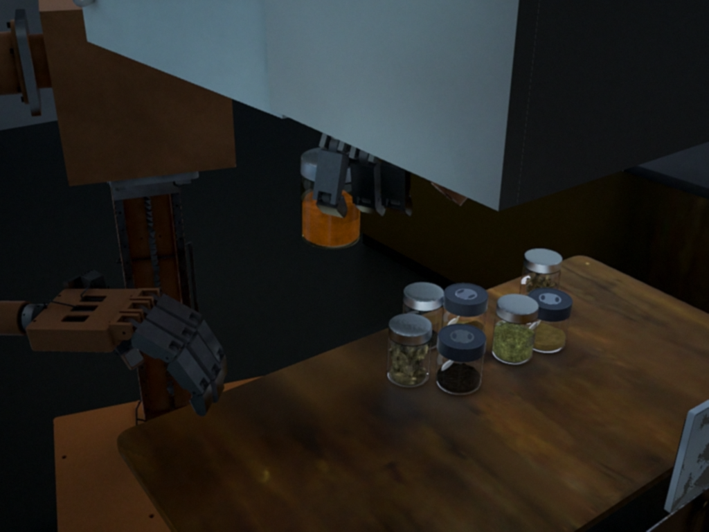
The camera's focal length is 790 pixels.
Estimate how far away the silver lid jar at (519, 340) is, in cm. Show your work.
Physical size ~ 8.0 cm
Edge pixels: (493, 337), (534, 342)
Apparent size = sqrt((534 - 493)**2 + (342 - 337)**2) = 41 px
Depth = focal length * physical size / apparent size = 790 * 8.0 / 41 = 154.1 cm
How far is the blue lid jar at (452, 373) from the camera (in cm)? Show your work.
Physical size ~ 8.6 cm
Edge pixels: (435, 372), (481, 376)
Apparent size = sqrt((481 - 435)**2 + (376 - 372)**2) = 46 px
Depth = focal length * physical size / apparent size = 790 * 8.6 / 46 = 147.7 cm
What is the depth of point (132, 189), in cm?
163.3
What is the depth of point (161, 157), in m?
1.405
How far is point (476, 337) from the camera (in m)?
1.451
